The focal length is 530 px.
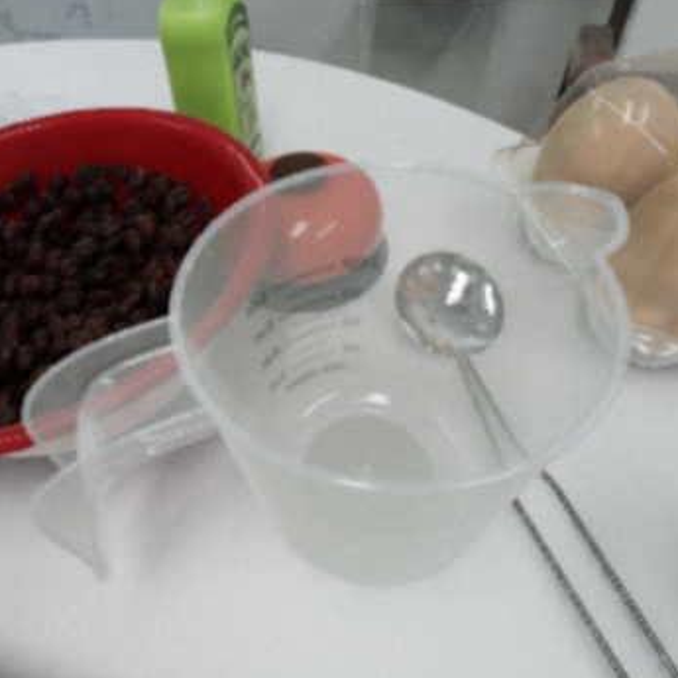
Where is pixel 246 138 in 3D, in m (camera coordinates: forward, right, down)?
(0.246, -0.047, -0.097)

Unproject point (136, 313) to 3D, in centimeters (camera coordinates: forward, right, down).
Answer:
(17.8, -7.3, -1.0)

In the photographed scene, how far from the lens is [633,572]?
159 mm

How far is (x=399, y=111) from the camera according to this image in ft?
1.001

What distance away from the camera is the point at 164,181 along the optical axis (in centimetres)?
20.7

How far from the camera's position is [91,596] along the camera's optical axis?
0.146m

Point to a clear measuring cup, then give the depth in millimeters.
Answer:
(305,297), 155 millimeters

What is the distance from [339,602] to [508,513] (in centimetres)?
5.4

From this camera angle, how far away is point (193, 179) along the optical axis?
8.13 inches

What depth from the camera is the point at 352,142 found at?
286 mm

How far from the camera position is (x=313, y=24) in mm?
985

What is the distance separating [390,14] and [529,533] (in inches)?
39.91

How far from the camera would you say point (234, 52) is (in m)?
0.214
